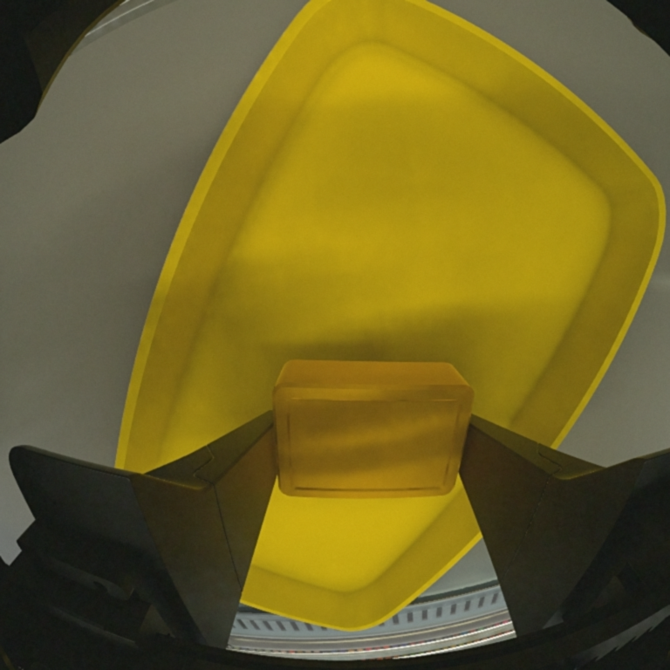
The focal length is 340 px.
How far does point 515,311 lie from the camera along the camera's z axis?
122 mm

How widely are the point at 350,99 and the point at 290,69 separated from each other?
2.6 centimetres

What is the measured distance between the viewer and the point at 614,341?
3.97 inches

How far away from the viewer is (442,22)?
75 mm

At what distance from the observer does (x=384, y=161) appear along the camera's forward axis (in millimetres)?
109

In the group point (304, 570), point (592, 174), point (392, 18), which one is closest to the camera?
point (392, 18)

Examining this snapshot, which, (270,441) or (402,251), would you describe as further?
(402,251)

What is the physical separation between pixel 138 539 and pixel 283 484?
64mm

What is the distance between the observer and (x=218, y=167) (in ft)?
0.293

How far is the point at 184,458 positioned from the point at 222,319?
2.68 inches

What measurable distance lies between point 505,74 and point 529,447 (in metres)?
0.119

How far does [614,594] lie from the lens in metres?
0.031

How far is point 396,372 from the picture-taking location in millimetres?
97

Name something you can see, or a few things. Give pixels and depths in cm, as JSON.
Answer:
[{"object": "orange-yellow block", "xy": [404, 407], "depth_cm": 9.0}]

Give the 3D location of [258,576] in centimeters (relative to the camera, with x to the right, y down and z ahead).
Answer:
(-4.3, 13.4, 15.5)

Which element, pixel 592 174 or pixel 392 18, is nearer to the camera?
pixel 392 18

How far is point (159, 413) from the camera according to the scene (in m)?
0.126

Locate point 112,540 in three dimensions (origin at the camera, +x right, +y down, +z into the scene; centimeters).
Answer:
(-3.3, 3.1, 3.8)
